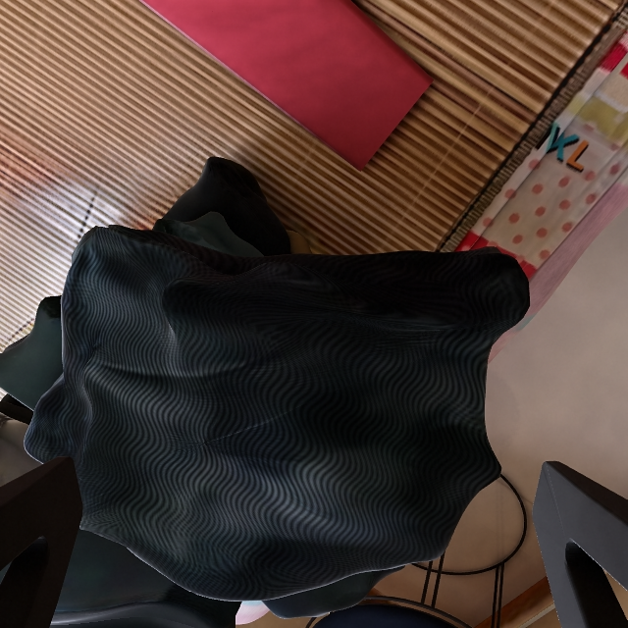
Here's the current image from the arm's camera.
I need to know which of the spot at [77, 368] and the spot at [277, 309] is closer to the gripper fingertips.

spot at [277, 309]

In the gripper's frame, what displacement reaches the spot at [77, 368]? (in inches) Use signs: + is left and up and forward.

6.2, -4.8, 9.8

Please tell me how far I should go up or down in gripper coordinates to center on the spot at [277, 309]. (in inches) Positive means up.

-1.8

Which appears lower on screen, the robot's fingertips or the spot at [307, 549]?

the spot at [307, 549]

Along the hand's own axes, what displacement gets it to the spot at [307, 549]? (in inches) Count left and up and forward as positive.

0.1, -8.2, 6.9

